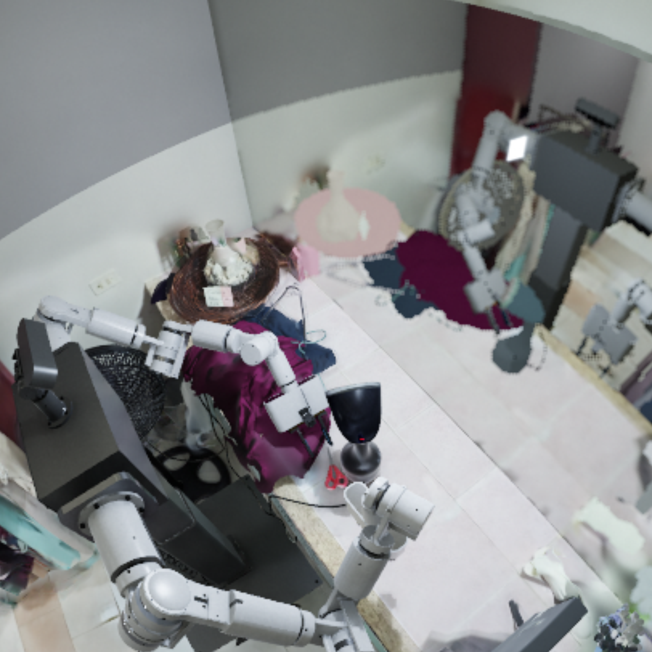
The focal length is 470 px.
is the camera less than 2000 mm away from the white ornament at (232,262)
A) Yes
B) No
A)
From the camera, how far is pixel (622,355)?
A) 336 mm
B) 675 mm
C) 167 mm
B)
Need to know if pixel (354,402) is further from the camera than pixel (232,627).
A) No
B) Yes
B)
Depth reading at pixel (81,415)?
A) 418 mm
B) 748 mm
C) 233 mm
B)
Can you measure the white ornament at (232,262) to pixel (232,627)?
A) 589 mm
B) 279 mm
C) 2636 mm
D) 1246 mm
D)
